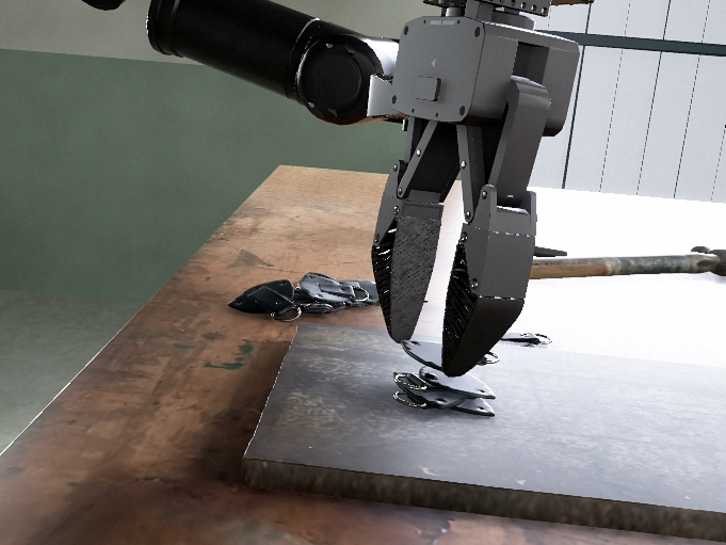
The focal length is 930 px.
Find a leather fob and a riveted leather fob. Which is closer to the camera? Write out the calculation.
Leather fob: at (277, 302), depth ≈ 69.9 cm
Riveted leather fob: at (467, 383), depth ≈ 50.4 cm
Compare the depths: 50.4 < 69.9
Answer: riveted leather fob
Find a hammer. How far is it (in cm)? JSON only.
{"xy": [718, 258], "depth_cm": 95.6}
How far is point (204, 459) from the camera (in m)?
0.449
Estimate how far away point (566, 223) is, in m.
1.230
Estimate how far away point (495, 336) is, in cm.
44.9
